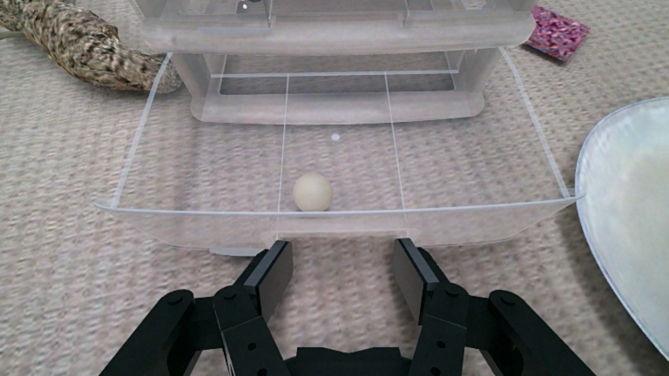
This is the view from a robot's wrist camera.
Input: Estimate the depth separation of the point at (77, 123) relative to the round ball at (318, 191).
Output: My estimate is 6.0 cm.
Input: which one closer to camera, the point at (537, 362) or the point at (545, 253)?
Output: That's the point at (537, 362).
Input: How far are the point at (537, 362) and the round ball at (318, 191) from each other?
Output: roughly 10.8 cm
